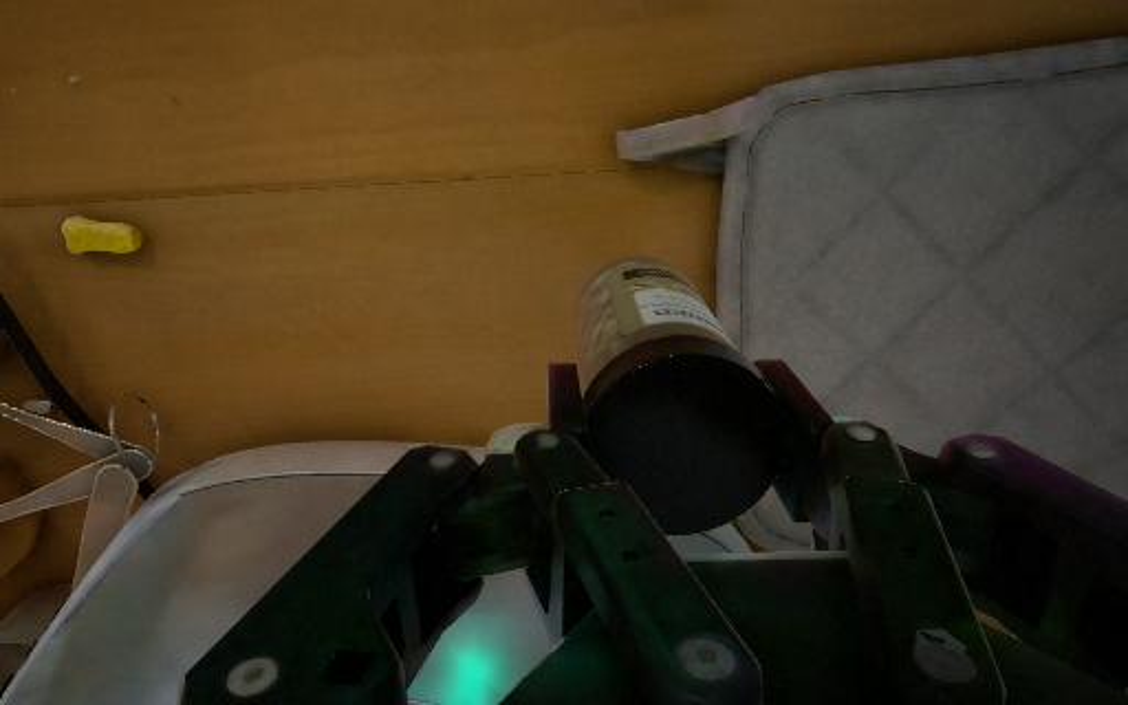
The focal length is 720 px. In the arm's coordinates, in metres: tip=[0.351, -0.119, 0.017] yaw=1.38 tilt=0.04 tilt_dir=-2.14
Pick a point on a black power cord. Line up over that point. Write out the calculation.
Black power cord: pixel (14, 329)
Going straight down, the gripper lands at: (639, 322)
Gap right in the image ≈ -0.236 m
Gap up in the image ≈ -0.020 m
Image right, in the arm's axes = (cos(yaw), sin(yaw)) = (cos(1.38), sin(1.38)) = (0.190, 0.982)
Image up, in the arm's axes = (-sin(yaw), cos(yaw)) = (-0.982, 0.190)
Move = gap right * image right + gap up * image up = -0.236 * (0.190, 0.982) + (-0.020) * (-0.982, 0.190) = (-0.025, -0.236) m
Goal = tip + move = (0.351, -0.119) + (-0.025, -0.236) = (0.326, -0.355) m
Distance to move = sqrt((-0.025)^2 + (-0.236)^2) = 0.237 m
Lined up already (within 0.02 m)? 0.237 >= 0.02, so no
